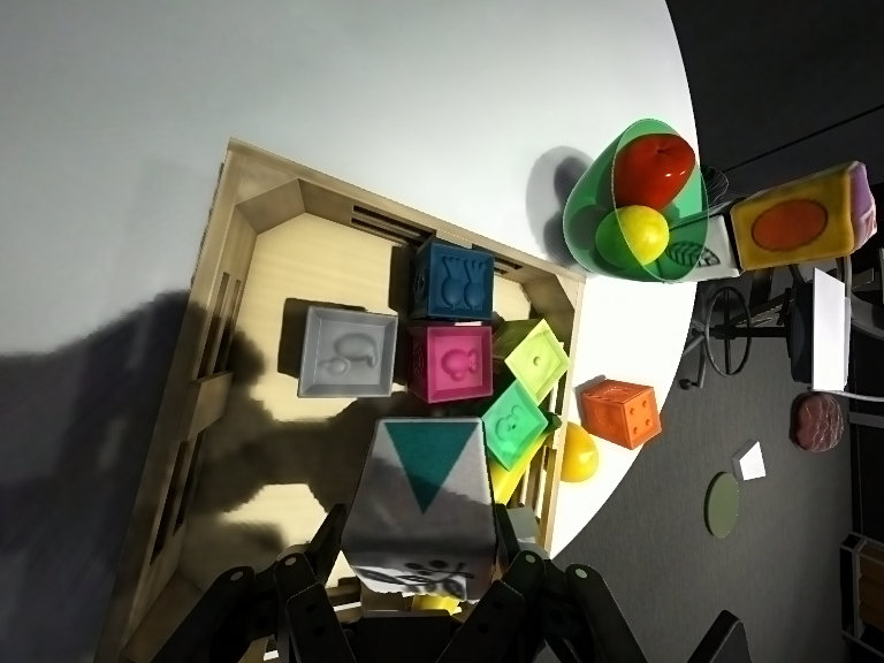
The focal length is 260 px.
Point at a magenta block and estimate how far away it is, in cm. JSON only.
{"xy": [451, 374], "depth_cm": 18.9}
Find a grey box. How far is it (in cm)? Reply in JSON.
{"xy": [333, 370], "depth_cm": 15.8}
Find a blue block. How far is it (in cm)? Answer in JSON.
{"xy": [447, 273], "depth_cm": 19.0}
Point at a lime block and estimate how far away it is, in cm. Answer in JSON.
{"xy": [532, 355], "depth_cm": 22.0}
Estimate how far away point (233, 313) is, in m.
0.175
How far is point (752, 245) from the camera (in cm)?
29.4
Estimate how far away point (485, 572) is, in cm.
13.1
